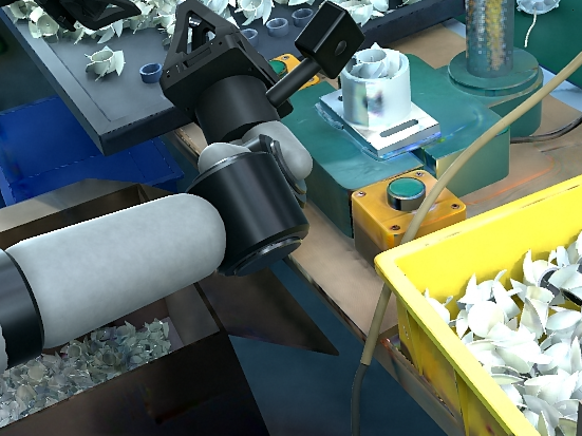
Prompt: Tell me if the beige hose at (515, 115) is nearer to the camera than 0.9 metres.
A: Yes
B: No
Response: A

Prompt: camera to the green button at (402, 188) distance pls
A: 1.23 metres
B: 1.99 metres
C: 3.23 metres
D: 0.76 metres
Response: D

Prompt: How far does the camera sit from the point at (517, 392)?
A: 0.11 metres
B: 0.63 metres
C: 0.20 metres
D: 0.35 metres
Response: B

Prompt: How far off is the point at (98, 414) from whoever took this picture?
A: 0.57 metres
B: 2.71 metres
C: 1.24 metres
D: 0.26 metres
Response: C

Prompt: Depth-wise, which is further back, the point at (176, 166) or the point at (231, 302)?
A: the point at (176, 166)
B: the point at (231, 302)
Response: A

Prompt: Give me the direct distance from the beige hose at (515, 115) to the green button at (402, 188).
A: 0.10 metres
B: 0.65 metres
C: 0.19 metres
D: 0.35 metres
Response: A

